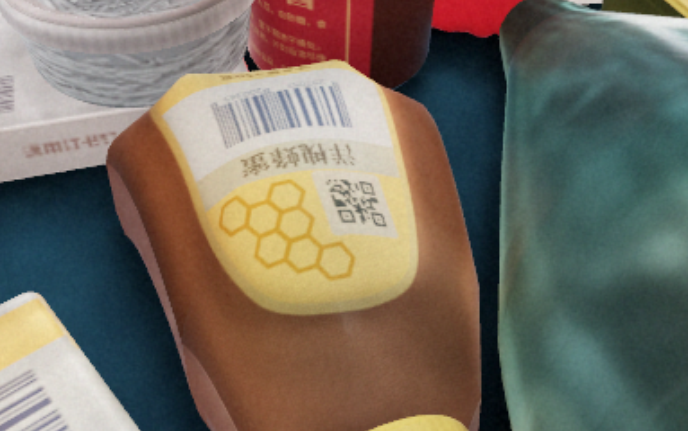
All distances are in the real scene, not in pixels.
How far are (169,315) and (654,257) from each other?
0.101 metres

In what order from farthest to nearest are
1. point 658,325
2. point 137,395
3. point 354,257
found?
point 137,395 > point 354,257 > point 658,325

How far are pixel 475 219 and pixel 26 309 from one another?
11.1 centimetres

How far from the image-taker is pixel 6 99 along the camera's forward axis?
7.83 inches

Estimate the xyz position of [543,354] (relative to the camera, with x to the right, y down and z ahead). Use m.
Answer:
(0.027, 0.019, 0.104)

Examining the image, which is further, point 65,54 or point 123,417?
point 65,54

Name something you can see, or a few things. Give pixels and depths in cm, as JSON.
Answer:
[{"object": "small clear round container", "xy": [72, 76], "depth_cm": 19.0}, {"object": "honey bottle", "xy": [320, 290], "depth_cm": 13.7}]

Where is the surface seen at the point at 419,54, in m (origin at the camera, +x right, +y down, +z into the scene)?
(0.023, -0.048, 0.227)

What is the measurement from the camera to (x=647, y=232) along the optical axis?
9.3 cm

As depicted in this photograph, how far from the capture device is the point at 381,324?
0.135m

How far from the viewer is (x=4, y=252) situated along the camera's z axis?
0.189m

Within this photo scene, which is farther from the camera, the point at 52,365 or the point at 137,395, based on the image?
the point at 137,395

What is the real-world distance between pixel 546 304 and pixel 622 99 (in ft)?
0.121

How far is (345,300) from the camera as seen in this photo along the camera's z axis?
135 millimetres

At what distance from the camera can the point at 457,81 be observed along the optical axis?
239 millimetres

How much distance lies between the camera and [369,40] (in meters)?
0.210

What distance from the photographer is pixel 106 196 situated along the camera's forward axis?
0.202 meters

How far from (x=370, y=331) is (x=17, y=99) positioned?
0.119 meters
